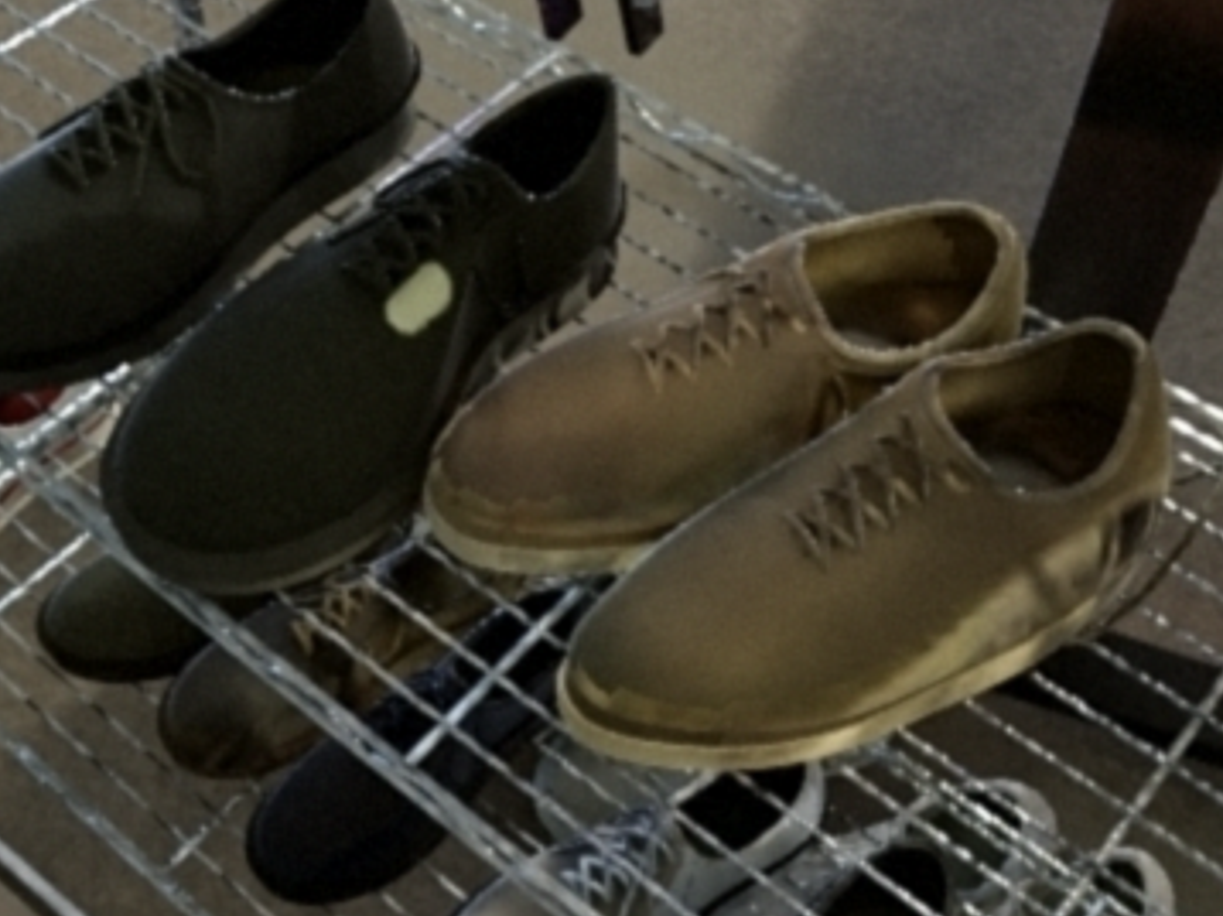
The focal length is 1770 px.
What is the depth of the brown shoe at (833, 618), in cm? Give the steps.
Physical span: about 26.4 cm
Edges: (628, 759), (1164, 392)
Span in pixels = sqrt((1164 - 628)^2 + (759 - 392)^2) = 650 px
Depth = focal length * physical span / span in pixels = 1770 * 26.4 / 650 = 71.9 cm
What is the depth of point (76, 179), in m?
0.821
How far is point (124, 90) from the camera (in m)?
0.838
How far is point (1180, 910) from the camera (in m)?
1.297
